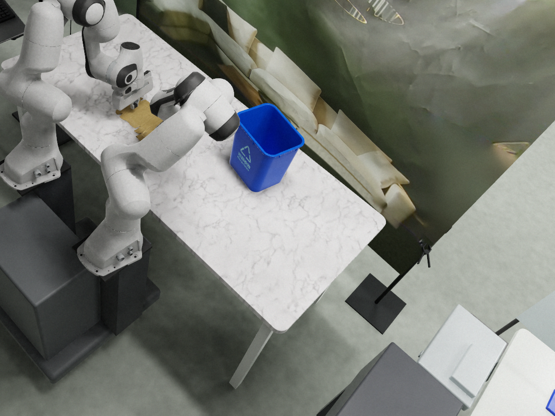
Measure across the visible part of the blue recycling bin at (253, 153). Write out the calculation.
Real size ≈ 29.4 cm
Edge pixels: (234, 169), (288, 120)
Size in the image = √((288 - 234)² + (169 - 120)²) = 73 px
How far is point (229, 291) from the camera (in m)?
2.600
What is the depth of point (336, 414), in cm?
156.6
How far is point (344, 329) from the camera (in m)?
2.599
